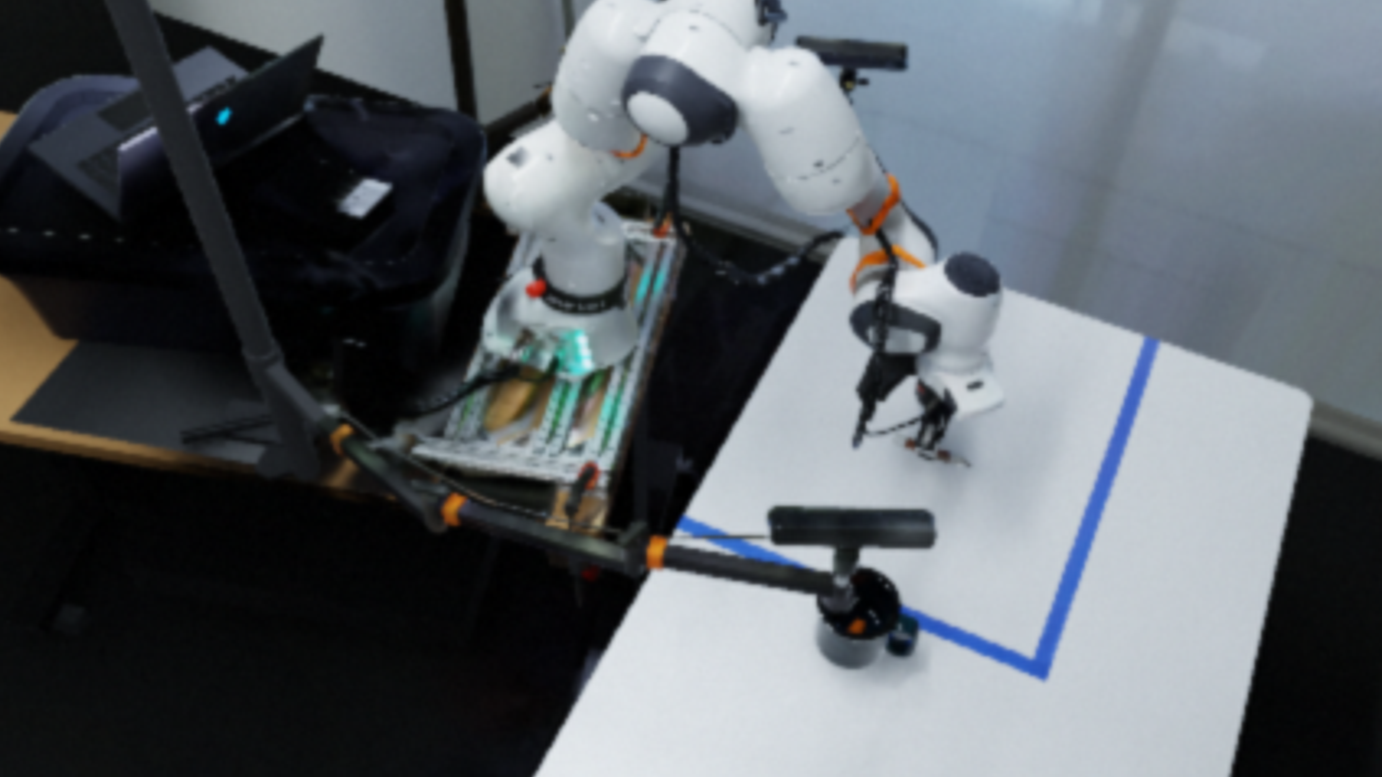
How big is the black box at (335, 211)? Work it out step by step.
Physical size ≈ 17.2 cm
Edge pixels: (262, 182), (384, 231)
Apparent size = √((384 − 262)² + (231 − 182)²) = 131 px
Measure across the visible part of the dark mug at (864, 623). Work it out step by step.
Physical size ≈ 12.3 cm
Edge pixels: (820, 652), (901, 600)
Apparent size = √((901 − 820)² + (652 − 600)²) = 96 px
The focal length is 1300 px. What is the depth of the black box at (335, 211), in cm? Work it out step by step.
Depth = focal length × physical size ÷ apparent size = 1300 × 17.2 ÷ 131 = 170.7 cm
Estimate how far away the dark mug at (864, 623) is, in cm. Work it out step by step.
Depth = focal length × physical size ÷ apparent size = 1300 × 12.3 ÷ 96 = 166.6 cm
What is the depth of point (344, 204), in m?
1.73
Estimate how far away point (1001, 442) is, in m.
1.87
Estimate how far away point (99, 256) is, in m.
1.68
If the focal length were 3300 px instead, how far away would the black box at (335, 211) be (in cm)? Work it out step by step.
Depth = focal length × physical size ÷ apparent size = 3300 × 17.2 ÷ 131 = 433.3 cm
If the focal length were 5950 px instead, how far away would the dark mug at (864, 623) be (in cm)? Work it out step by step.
Depth = focal length × physical size ÷ apparent size = 5950 × 12.3 ÷ 96 = 762.3 cm
